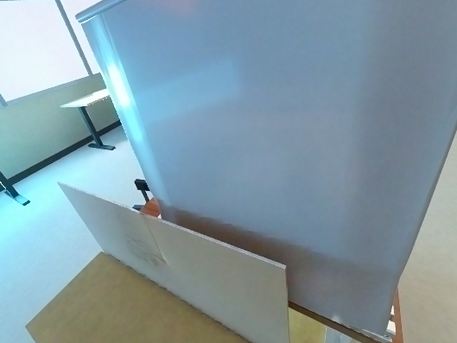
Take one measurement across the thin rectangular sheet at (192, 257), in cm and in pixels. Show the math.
Physical size ~ 47.8 cm
Endpoints: (84, 190), (288, 317)
Size in pixels = sqrt((288 - 84)**2 + (317 - 190)**2) = 240 px
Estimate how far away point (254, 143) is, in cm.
23.6
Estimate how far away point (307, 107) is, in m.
0.189
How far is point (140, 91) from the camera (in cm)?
29.1
